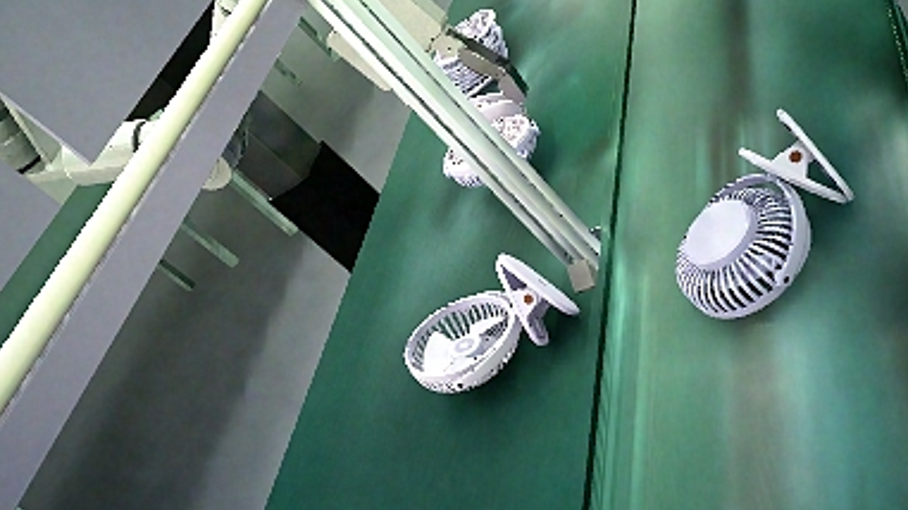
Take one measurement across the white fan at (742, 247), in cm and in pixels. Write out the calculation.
Actual size ~ 18.8 cm
Endpoints: (698, 309), (815, 147)
Size in the image = sqrt((815 - 698)**2 + (309 - 147)**2) = 200 px
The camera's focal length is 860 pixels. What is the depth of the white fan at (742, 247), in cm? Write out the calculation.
Distance = focal length * actual size / size in the image = 860 * 18.8 / 200 = 80.8 cm
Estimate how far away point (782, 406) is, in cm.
73.9
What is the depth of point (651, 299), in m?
0.936
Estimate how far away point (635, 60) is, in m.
1.298
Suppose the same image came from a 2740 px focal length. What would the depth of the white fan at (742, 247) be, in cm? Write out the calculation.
Distance = focal length * actual size / size in the image = 2740 * 18.8 / 200 = 257.6 cm
